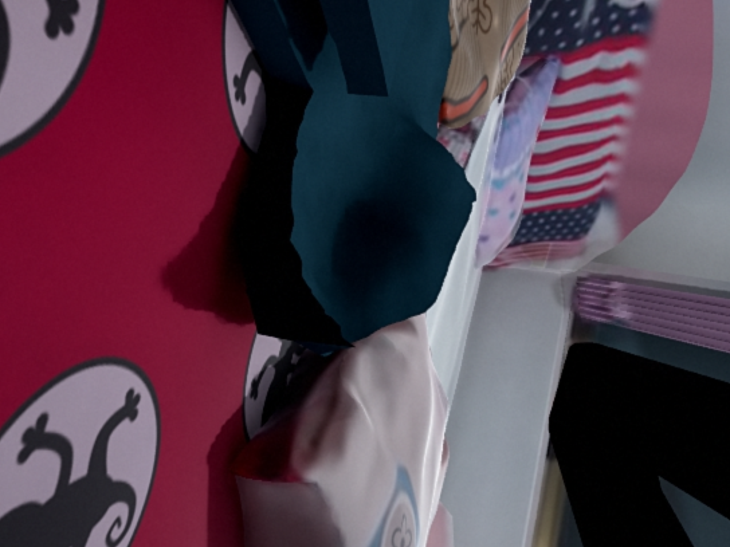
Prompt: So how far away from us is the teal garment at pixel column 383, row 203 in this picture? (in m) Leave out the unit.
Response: 0.411

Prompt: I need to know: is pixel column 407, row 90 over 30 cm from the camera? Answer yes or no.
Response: Yes.

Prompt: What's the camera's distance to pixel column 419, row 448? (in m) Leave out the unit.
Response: 0.443

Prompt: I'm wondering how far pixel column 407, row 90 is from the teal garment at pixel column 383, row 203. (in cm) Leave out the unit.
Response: 11.9

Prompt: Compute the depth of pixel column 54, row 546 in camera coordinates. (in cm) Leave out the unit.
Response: 20.2

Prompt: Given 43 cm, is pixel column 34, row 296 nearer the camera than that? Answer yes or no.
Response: Yes.

